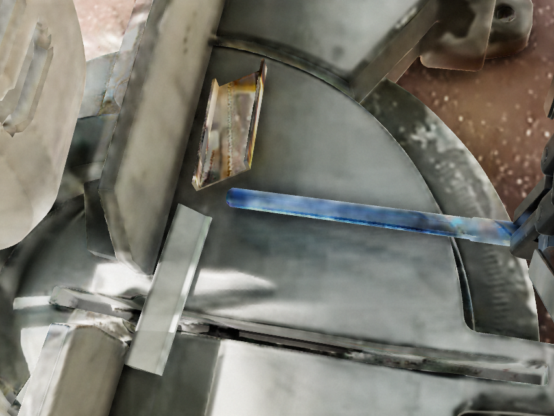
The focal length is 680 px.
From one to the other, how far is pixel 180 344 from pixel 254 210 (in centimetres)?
6.2

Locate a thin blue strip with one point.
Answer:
[423, 223]

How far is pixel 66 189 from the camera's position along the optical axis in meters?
0.290

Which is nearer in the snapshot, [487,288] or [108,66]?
[487,288]

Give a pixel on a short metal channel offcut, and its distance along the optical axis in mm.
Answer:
(219, 162), 292 mm

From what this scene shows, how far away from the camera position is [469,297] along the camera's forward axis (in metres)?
0.291

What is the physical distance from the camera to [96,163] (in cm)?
27.9

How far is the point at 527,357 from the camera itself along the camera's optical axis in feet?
0.808

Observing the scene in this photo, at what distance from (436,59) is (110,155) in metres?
0.199

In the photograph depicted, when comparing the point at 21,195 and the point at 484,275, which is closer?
the point at 21,195

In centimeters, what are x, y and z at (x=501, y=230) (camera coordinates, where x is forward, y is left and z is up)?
(24.7, -8.2, -0.8)

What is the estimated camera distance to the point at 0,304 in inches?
11.15

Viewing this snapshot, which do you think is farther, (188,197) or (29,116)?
(188,197)

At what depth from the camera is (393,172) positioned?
0.281 meters

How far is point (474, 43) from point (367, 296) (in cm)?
16.0

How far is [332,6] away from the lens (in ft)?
1.042

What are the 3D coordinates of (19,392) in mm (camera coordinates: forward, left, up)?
(267, 101, -72)

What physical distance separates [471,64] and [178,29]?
16.8 cm

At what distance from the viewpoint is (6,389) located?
26.9 cm
